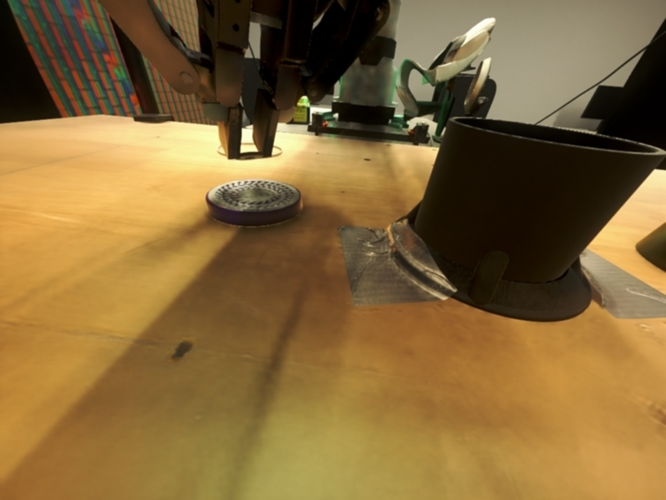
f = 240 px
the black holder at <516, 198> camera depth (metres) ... 0.091
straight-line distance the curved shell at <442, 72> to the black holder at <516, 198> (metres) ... 0.571
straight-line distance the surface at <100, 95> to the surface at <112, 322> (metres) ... 0.984
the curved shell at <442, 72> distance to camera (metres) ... 0.506
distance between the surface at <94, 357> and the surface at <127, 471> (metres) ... 0.039
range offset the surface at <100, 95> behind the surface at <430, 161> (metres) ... 0.359
